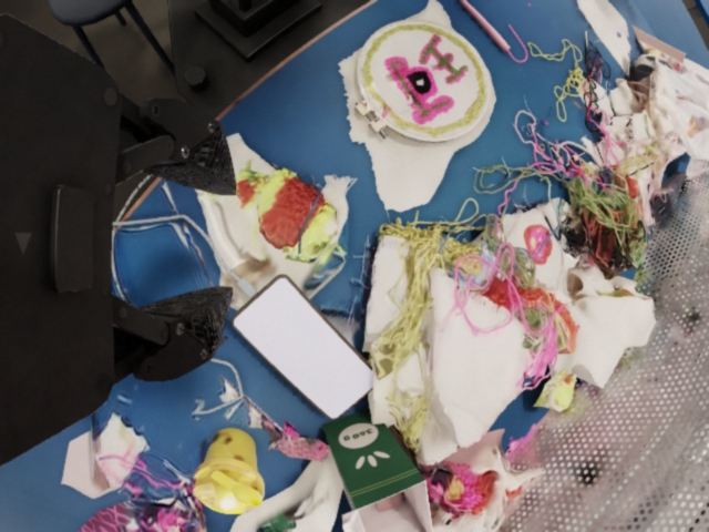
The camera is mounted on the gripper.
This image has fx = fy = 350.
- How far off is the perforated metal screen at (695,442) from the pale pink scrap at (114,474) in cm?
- 73.4 cm
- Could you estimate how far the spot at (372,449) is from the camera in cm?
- 32.4 cm
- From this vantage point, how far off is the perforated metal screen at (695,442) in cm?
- 23.5 cm
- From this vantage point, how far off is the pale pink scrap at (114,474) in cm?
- 32.9 cm
